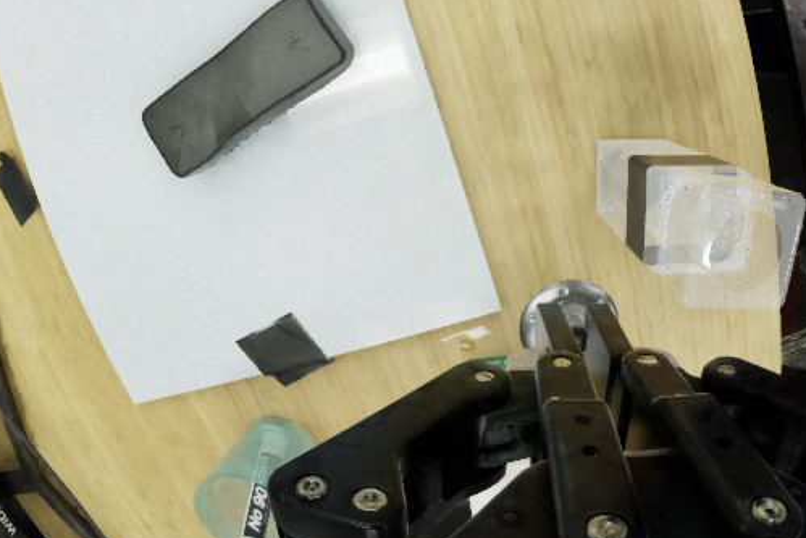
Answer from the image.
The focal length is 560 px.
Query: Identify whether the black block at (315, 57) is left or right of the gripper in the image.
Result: Easy: left.
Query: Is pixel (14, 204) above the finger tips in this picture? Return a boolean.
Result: True.
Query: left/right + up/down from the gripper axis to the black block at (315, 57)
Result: You'd move 4.5 inches left and 3.6 inches up.
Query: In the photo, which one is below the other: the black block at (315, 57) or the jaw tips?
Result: The jaw tips appear below the black block at (315, 57) in the photo.
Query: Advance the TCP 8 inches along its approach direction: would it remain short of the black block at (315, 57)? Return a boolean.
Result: False
